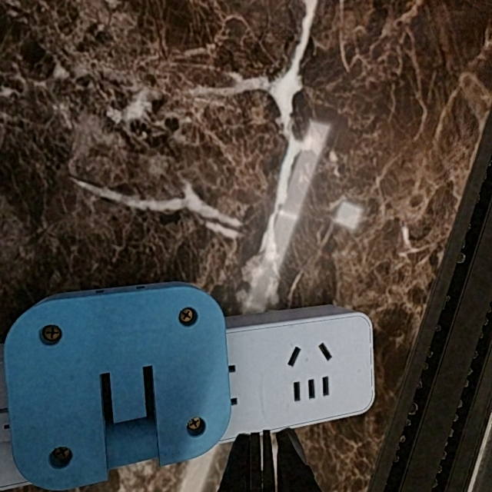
What's the hand-relative offset to the spot at (157, 19) in mm? Answer in a sentence. Expressed in the hand's own frame, the displacement to the spot at (157, 19) is 40 mm left, 98 mm up and 124 mm forward.
how much do i slide the jaws over and up or down so they're lined up on the spot at (15, 186)
Report lengths in mm. Answer in a sentence. Along its own axes, the gripper should go toward the spot at (15, 186) by 92 mm left and 40 mm up.
L/R offset to the blue square plug at (126, 394) from the tips in mm? Answer in a sentence. In the left-right direction, the blue square plug at (126, 394) is displaced from the claw by 40 mm left.
Does reaching the spot at (482, 197) mean moving the hand left or right? Answer in a sentence. The spot at (482, 197) is positioned to the gripper's right.
Point the gripper at the spot at (482, 197): going by the camera picture, up or down? Answer in a sentence. For the jaws to point directly at the spot at (482, 197), the camera frame direction is up.
